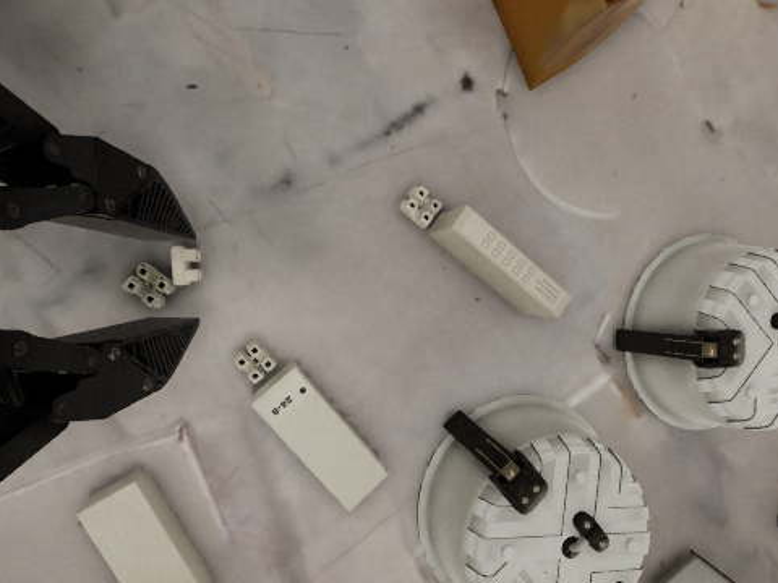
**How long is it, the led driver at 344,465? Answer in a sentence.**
The longest measurement of the led driver at 344,465 is around 3.9 inches.

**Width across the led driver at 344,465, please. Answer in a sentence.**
In reality, the led driver at 344,465 is 1.4 inches wide.

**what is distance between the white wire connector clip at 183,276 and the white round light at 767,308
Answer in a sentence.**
Taking depth into account, the white wire connector clip at 183,276 and the white round light at 767,308 are 15.3 inches apart.

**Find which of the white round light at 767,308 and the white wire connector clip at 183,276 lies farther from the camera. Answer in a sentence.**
For the white round light at 767,308 versus the white wire connector clip at 183,276, the deeper object is the white round light.

